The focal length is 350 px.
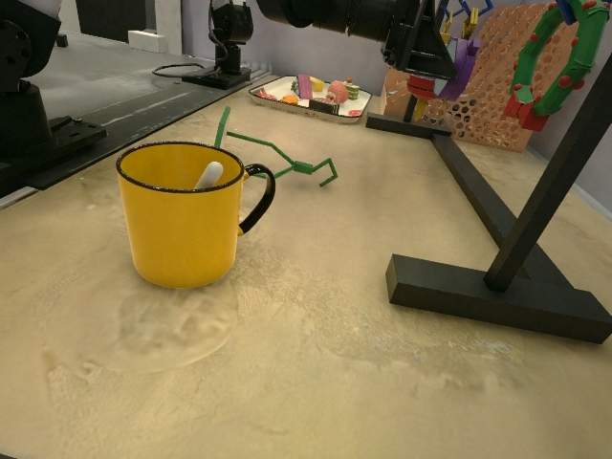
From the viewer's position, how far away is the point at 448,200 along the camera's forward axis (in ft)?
1.63

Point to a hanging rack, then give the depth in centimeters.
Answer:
(535, 311), 27.8 centimeters

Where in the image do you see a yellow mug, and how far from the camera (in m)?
(162,174), 0.294 m

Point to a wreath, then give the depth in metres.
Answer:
[586,49], 0.232 metres

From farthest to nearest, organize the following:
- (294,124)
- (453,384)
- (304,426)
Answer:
(294,124)
(453,384)
(304,426)

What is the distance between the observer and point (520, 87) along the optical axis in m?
0.30

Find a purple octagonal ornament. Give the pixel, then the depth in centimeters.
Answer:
(461, 52), 46.5 centimeters

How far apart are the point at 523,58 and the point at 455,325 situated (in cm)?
24.0

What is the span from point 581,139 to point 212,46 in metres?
1.17

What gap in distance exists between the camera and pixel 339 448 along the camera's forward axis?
0.19m

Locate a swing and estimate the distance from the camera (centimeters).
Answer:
(224, 122), 37.7 centimeters

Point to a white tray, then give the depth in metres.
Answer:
(275,87), 0.936 metres

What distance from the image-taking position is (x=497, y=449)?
0.667ft

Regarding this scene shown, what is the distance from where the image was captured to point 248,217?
32.0 centimetres

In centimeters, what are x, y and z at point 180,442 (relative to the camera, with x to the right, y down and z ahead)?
(-6.5, 11.1, 18.0)

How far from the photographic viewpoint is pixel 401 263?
0.30m

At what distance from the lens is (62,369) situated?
20.3 centimetres

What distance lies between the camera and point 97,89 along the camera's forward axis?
67.1cm

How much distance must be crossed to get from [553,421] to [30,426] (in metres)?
0.30

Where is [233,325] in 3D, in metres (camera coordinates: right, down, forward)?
(-0.052, 0.069, 0.249)

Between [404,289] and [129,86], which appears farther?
[129,86]

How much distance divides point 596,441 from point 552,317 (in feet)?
0.29
